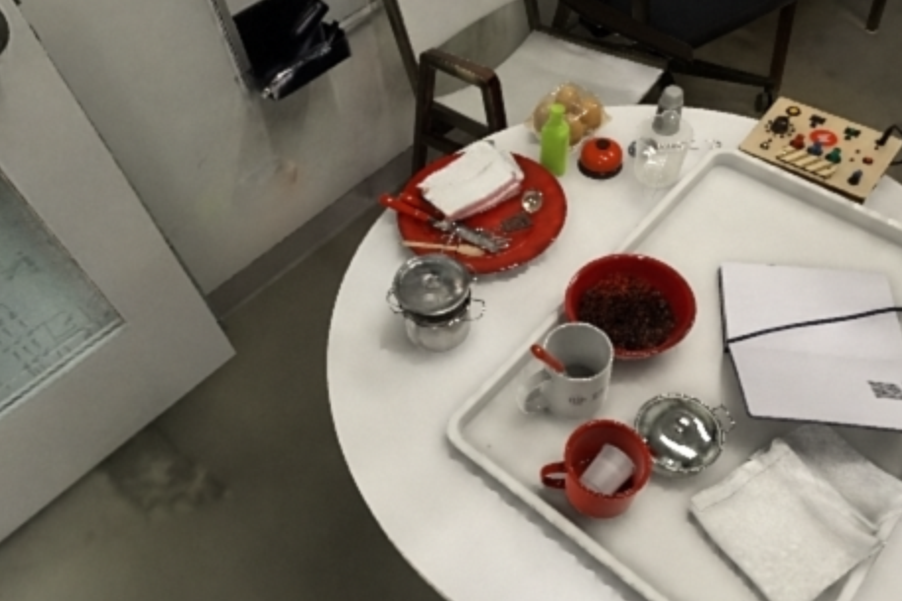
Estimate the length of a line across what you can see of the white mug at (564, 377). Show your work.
Real size ~ 11.6 cm
Edge pixels: (558, 415), (573, 323)
Size in pixels = sqrt((573 - 558)**2 + (415 - 323)**2) = 93 px
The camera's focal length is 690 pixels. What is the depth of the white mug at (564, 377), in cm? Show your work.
Depth = focal length * real size / size in pixels = 690 * 11.6 / 93 = 86.1 cm
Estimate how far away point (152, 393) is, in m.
1.71
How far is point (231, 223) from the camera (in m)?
1.78
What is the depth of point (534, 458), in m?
0.83
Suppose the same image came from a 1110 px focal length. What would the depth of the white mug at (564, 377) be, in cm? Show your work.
Depth = focal length * real size / size in pixels = 1110 * 11.6 / 93 = 138.5 cm
